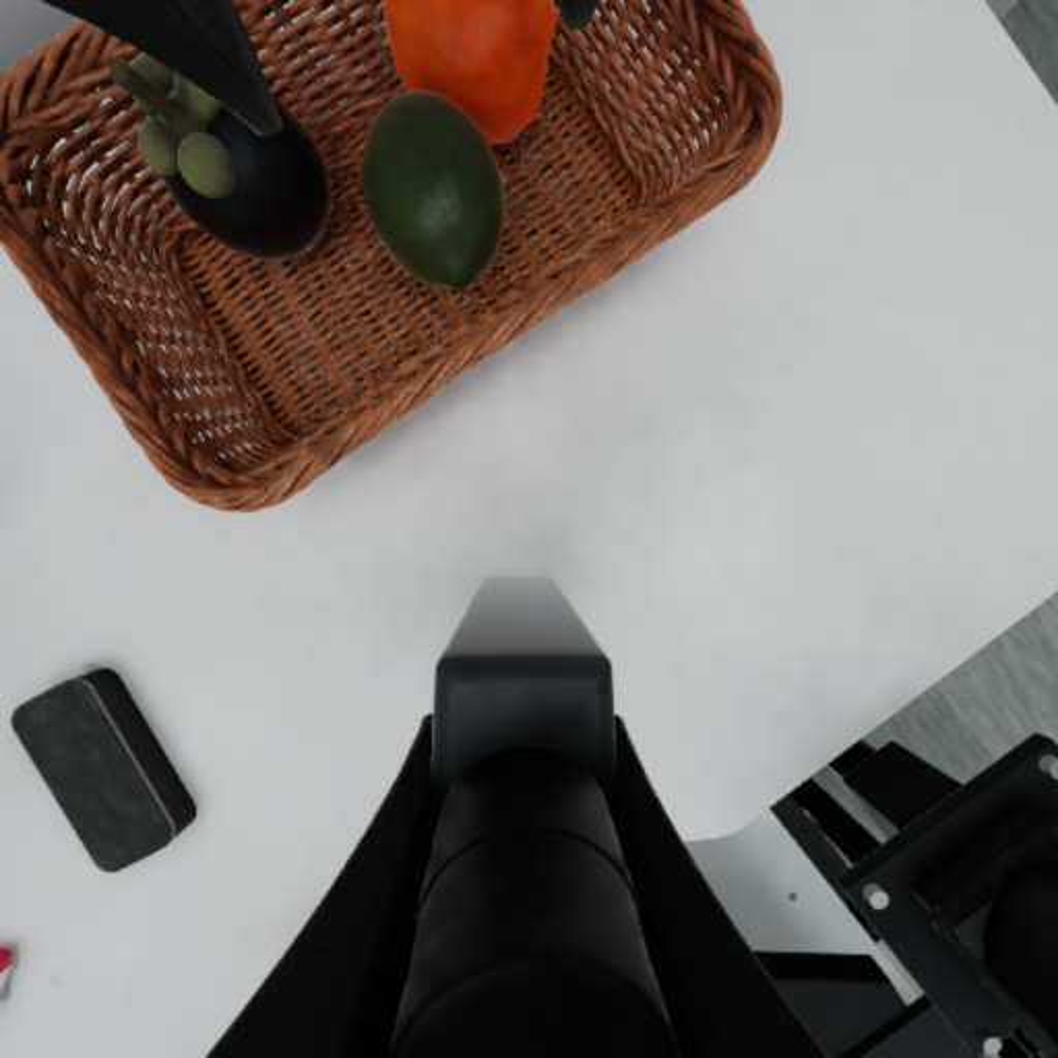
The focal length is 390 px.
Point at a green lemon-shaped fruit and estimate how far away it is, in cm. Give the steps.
Position in the image: (412, 180)
Edge pixels: (363, 190), (503, 190)
Apparent size = 503 - 363 = 140 px
True size ≈ 5.8 cm
Depth = focal length * true size / apparent size = 390 * 5.8 / 140 = 16.2 cm
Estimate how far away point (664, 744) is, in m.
0.24
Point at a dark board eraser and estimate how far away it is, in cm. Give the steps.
Position in the image: (110, 804)
Edge pixels: (56, 686), (155, 851)
Apparent size = sqrt((155 - 56)^2 + (851 - 686)^2) = 192 px
True size ≈ 10.9 cm
Depth = focal length * true size / apparent size = 390 * 10.9 / 192 = 22.1 cm
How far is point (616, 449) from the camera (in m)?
0.23
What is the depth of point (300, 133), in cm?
16.6
